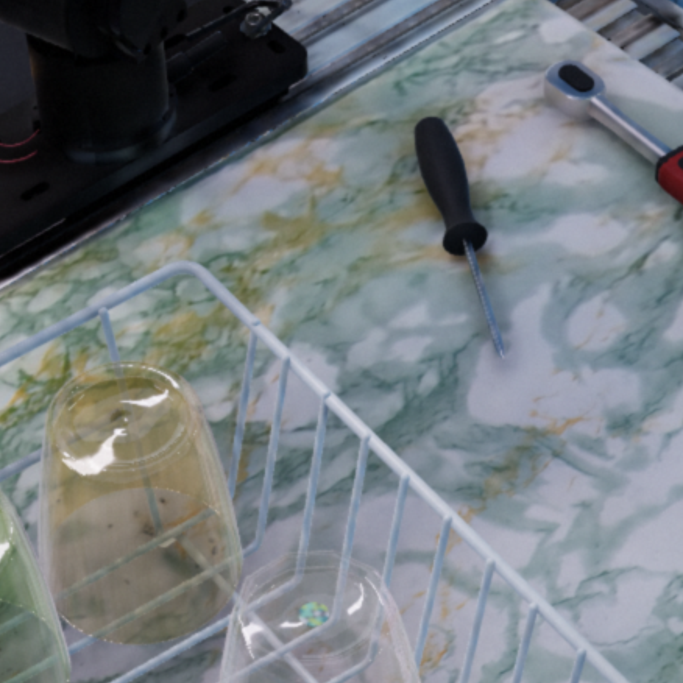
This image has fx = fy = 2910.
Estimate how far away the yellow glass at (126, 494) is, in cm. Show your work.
True span ≈ 11.4 cm
Edges: (98, 365), (160, 642)
Span in the image = √((160 − 98)² + (642 − 365)²) = 284 px
Distance from the camera = focal length × true span / span in the image = 2910 × 11.4 / 284 = 116.8 cm
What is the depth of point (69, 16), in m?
1.261
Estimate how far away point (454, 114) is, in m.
1.384
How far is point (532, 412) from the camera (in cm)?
125.1
